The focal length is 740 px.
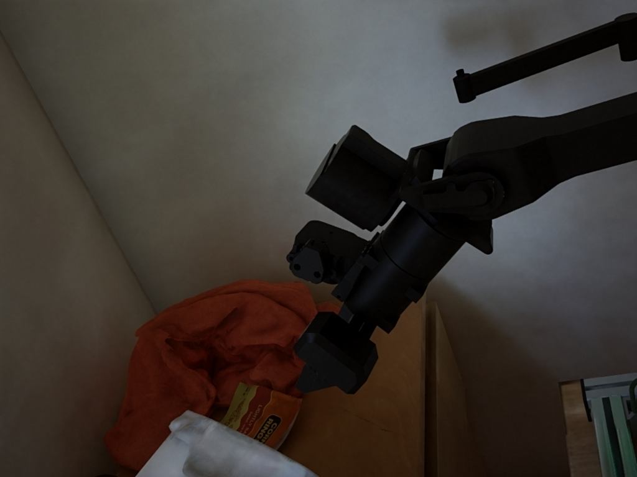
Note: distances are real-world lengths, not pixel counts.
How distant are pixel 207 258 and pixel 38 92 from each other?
0.41 m

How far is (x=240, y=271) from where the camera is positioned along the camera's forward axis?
1.37 m

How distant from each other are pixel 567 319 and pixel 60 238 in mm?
886

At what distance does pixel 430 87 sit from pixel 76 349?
0.69 m

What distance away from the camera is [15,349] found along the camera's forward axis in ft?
3.40

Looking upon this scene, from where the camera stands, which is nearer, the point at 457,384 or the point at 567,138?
the point at 567,138

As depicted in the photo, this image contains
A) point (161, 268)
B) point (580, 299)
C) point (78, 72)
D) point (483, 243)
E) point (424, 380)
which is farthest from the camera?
point (161, 268)

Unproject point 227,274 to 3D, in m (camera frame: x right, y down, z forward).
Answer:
(-0.170, 0.067, 1.380)

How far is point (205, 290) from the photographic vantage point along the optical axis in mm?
1406

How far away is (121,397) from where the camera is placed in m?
1.26

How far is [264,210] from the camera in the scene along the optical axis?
129.6cm

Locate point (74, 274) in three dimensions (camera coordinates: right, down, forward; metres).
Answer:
(-0.402, 0.059, 1.218)

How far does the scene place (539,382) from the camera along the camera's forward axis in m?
1.41

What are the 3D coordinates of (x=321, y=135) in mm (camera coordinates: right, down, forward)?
(6, -168, 1208)

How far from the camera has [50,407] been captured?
3.531ft

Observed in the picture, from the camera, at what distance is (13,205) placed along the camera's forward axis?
1.11 m

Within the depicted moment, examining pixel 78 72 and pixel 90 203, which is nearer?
pixel 78 72

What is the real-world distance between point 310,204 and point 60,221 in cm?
41.8

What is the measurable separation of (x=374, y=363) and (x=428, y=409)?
48.9cm

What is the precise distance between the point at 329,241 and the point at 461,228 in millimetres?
119

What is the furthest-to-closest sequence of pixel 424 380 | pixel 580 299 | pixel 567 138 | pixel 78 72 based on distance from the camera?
pixel 580 299 > pixel 78 72 > pixel 424 380 > pixel 567 138

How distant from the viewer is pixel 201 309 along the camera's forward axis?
1151mm
